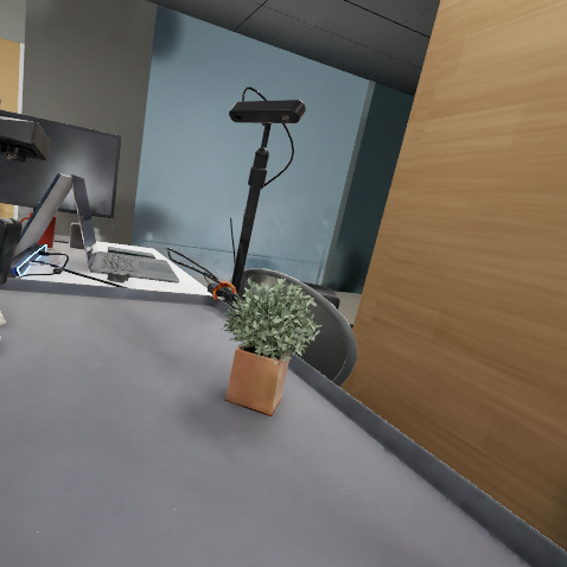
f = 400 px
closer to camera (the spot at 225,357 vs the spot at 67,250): spot at 225,357
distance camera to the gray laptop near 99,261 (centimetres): 116.3
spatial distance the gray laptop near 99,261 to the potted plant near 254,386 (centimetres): 90.5
